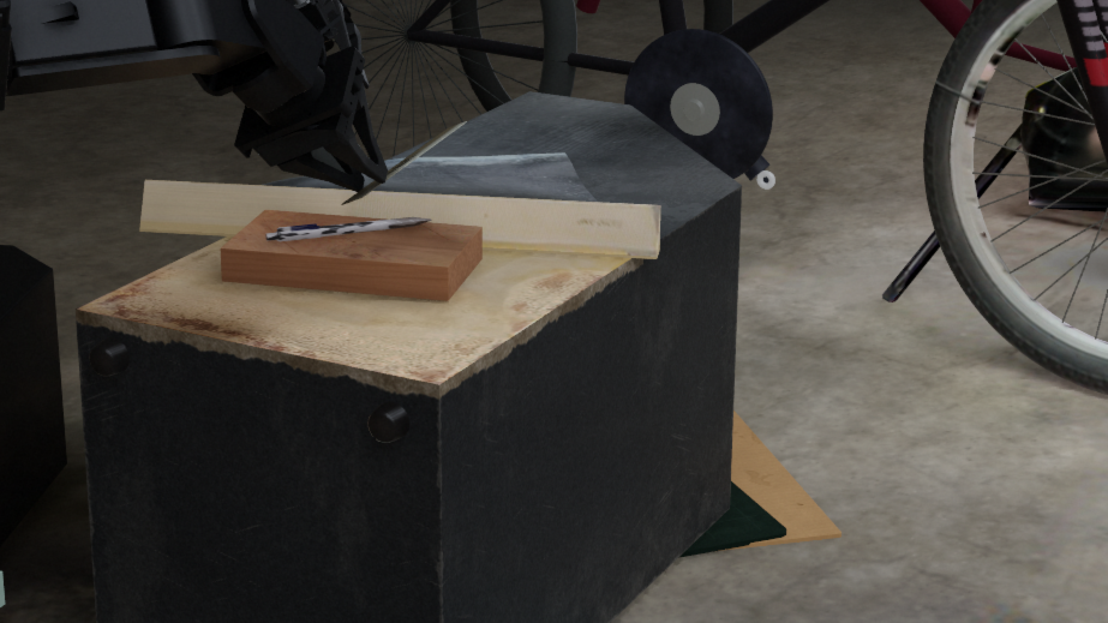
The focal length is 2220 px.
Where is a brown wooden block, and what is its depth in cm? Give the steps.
Pixel: (424, 246)
Edges: (224, 244), (477, 264)
Apparent size = √((477 − 224)² + (264 − 244)²) = 254 px
Actual size ≈ 20.8 cm
Distance from the camera = focal length × actual size ÷ apparent size = 2220 × 20.8 ÷ 254 = 181.8 cm
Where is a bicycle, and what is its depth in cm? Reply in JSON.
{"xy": [1008, 10], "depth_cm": 249.5}
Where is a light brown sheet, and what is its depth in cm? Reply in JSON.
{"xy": [772, 496], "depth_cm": 224.0}
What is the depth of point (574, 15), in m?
2.891
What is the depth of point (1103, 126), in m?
2.410
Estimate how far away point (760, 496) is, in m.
2.240
